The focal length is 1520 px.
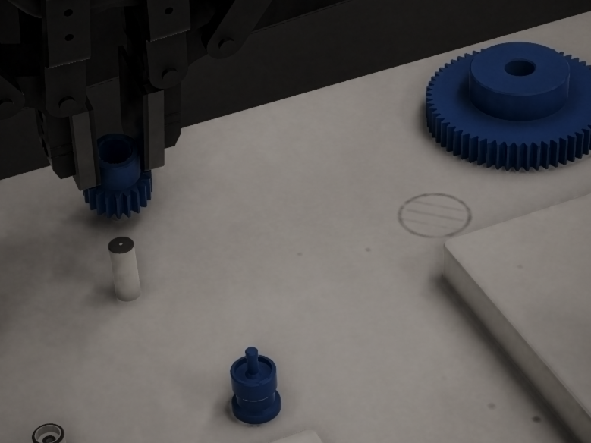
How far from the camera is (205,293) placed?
1.509ft

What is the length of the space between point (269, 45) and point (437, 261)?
5.98 inches

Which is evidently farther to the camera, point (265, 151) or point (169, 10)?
point (265, 151)

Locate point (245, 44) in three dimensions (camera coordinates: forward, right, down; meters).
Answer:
(0.586, -0.019, -0.068)

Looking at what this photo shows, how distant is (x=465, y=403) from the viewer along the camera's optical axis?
418 millimetres

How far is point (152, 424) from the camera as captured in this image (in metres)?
0.42

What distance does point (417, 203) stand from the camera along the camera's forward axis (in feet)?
1.61

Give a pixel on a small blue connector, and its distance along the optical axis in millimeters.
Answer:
[253,386], 407 millimeters

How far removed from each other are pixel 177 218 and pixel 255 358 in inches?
3.76

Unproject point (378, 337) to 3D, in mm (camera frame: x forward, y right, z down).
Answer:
(440, 24, 34)

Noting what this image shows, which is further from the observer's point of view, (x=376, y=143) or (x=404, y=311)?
(x=376, y=143)

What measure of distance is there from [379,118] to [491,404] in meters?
0.14

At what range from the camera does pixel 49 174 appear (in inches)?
20.19

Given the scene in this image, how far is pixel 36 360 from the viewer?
44.0cm

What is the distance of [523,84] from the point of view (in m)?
0.50

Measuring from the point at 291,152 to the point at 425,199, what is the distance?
2.05 inches

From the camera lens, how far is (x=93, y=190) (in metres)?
0.48

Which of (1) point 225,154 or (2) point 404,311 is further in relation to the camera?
(1) point 225,154
